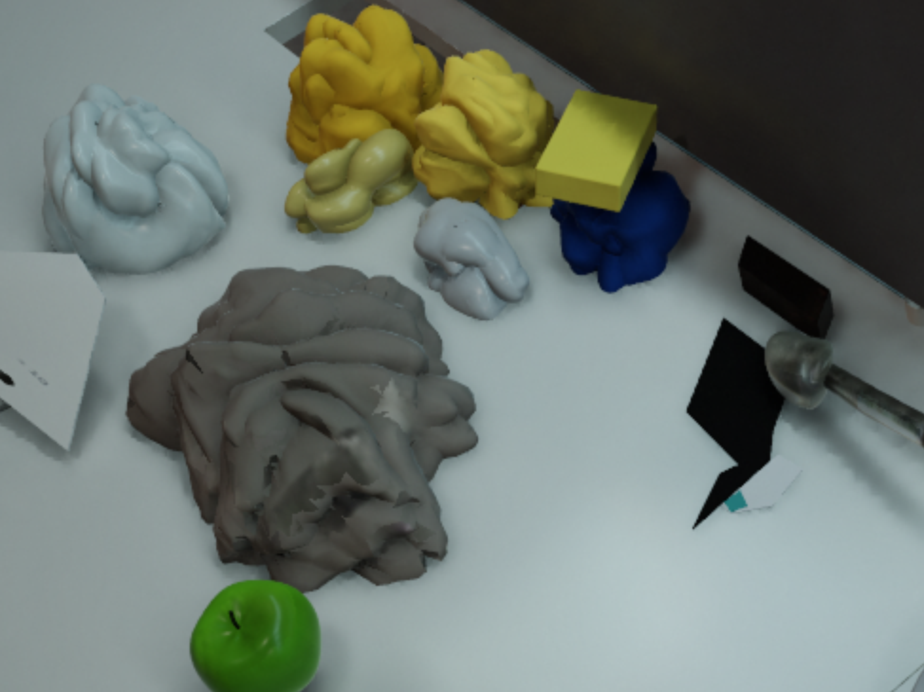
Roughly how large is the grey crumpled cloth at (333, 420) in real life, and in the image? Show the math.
Actual span ~ 20.6 cm
Endpoints: (199, 510), (441, 349)
Apparent span = sqrt((441 - 199)**2 + (510 - 349)**2) = 291 px
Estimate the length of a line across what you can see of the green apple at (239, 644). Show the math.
Actual span ~ 7.9 cm
Endpoints: (190, 644), (320, 644)
Apparent span = 320 - 190 = 130 px
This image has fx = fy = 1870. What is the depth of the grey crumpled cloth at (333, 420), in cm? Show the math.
Depth = focal length * actual span / apparent span = 1870 * 20.6 / 291 = 132.4 cm
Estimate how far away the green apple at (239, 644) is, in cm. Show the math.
Depth = focal length * actual span / apparent span = 1870 * 7.9 / 130 = 113.6 cm
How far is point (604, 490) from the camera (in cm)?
125.7
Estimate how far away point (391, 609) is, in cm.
122.1
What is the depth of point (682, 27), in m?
1.328
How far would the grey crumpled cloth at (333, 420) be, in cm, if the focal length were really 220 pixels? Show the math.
Depth = focal length * actual span / apparent span = 220 * 20.6 / 291 = 15.6 cm
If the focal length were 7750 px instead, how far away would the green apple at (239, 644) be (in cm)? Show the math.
Depth = focal length * actual span / apparent span = 7750 * 7.9 / 130 = 471.0 cm
